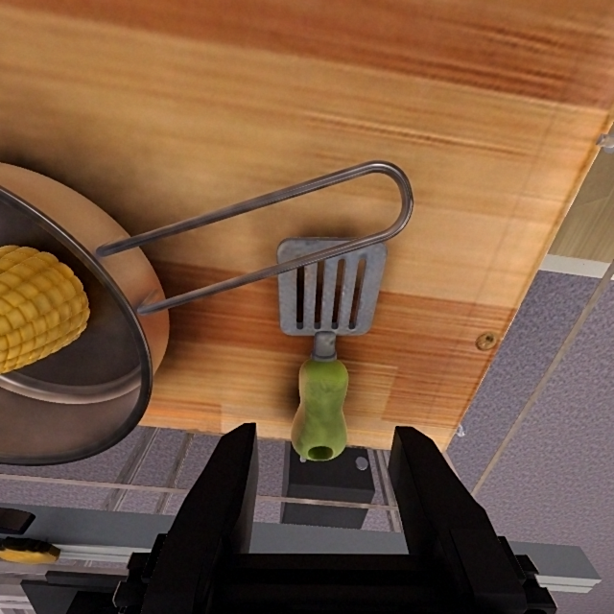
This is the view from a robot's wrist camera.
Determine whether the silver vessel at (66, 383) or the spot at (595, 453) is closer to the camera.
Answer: silver vessel at (66, 383)
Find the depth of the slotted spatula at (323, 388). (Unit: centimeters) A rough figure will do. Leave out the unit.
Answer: 10
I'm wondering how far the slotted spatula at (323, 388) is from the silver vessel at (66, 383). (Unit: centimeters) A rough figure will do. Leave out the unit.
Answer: 10
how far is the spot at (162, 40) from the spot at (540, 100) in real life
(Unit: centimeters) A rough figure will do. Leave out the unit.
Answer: 10
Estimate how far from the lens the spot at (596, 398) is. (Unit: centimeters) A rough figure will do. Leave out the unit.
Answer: 93
